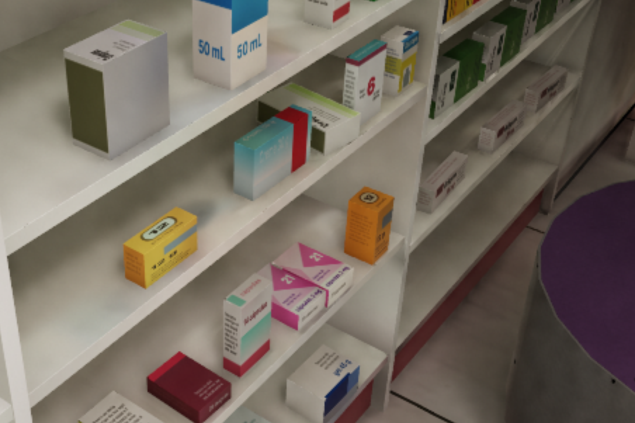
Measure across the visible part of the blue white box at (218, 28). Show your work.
Physical size ≈ 6.4 cm
Endpoints: (192, 28), (266, 28)
Size in the image = 266 − 192 = 74 px
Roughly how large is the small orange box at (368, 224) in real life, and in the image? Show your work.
Physical size ≈ 9.1 cm
Endpoints: (364, 261), (372, 190)
Size in the image = √((372 − 364)² + (261 − 190)²) = 71 px
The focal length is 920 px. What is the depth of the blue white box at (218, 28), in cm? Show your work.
Depth = focal length × physical size / size in the image = 920 × 6.4 / 74 = 79.6 cm
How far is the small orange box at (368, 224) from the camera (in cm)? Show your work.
Depth = focal length × physical size / size in the image = 920 × 9.1 / 71 = 117.9 cm
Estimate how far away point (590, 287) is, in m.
1.137
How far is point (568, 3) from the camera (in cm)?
149.1
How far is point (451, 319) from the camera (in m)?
1.565
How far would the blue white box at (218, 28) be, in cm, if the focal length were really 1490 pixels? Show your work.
Depth = focal length × physical size / size in the image = 1490 × 6.4 / 74 = 128.9 cm
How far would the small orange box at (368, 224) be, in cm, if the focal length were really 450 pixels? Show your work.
Depth = focal length × physical size / size in the image = 450 × 9.1 / 71 = 57.7 cm
